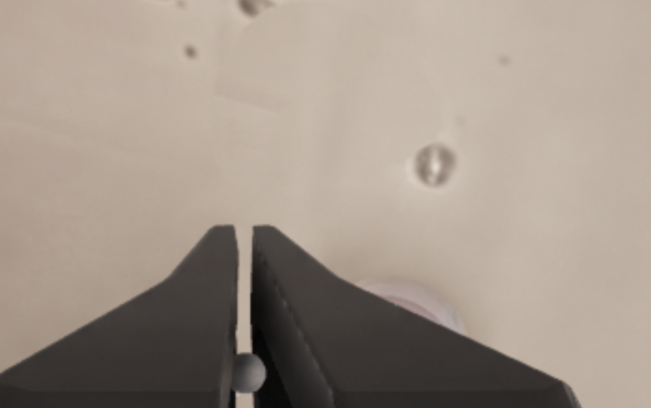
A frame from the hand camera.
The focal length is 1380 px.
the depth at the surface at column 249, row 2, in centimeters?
25.2
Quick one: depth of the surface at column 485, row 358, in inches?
4.6
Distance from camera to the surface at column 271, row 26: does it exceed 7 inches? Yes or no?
yes
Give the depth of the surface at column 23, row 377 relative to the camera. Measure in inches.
4.3
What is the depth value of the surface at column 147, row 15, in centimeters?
26.0
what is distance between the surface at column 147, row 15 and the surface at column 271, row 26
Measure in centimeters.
2.5
